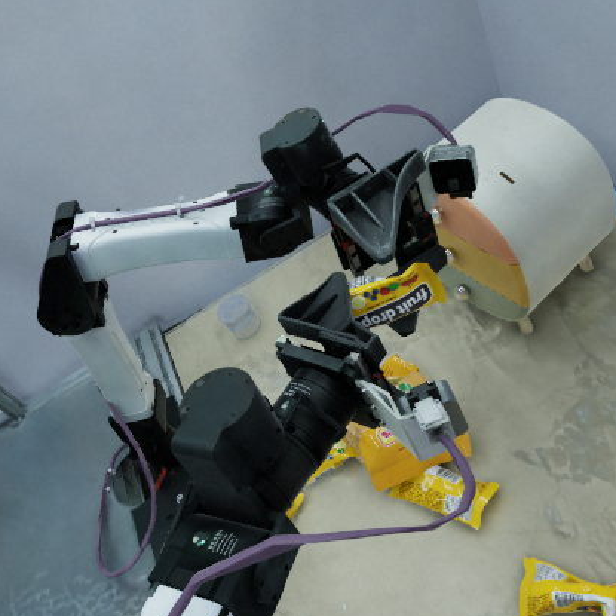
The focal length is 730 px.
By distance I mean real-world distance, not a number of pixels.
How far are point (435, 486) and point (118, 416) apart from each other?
412 mm

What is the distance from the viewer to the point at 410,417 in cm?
52.5

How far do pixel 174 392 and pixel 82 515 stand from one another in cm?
23.0

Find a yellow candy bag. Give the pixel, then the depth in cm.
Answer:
[367, 309], 64.0 cm

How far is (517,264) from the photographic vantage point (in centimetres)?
85.8

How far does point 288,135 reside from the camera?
2.302 ft

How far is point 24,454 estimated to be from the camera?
124.1 centimetres

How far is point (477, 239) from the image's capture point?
2.892 feet

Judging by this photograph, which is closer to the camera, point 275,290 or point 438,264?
point 438,264

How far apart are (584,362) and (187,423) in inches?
24.64

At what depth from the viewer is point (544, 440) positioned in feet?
2.976

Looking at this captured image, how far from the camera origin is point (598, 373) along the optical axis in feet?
3.055

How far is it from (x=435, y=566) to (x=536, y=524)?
12.4 cm

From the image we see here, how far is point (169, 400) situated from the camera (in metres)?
1.172

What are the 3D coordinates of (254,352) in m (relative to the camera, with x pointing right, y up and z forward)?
(-0.087, -0.071, 1.180)

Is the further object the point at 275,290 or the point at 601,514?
the point at 275,290

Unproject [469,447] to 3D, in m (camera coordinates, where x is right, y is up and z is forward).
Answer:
(0.196, -0.169, 0.909)

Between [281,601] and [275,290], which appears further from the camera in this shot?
[275,290]
